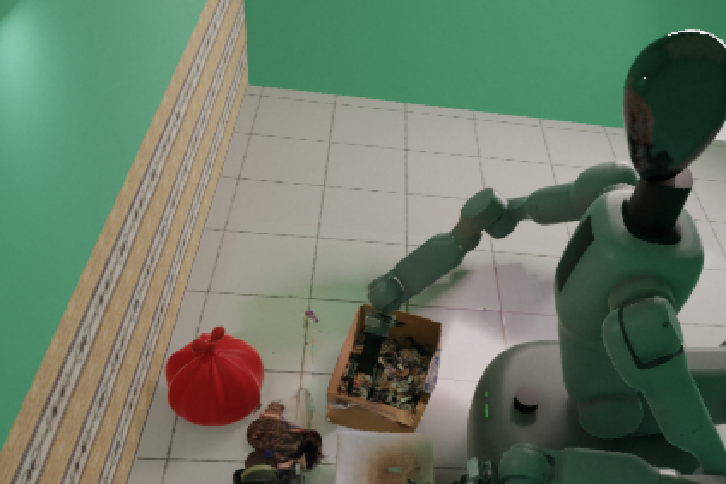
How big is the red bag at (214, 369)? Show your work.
Actual span ≈ 24.6 cm
Edge pixels: (214, 328), (214, 425)
Span in the image = 425 - 328 = 97 px
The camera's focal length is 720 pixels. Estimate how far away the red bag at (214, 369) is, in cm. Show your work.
Depth = focal length · actual span / span in the image = 720 · 24.6 / 97 = 182.6 cm
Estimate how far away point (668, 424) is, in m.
1.25
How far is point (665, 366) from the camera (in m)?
1.20
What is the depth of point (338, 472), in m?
1.68
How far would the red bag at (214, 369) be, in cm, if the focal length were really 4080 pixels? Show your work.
Depth = focal length · actual span / span in the image = 4080 · 24.6 / 97 = 1034.7 cm
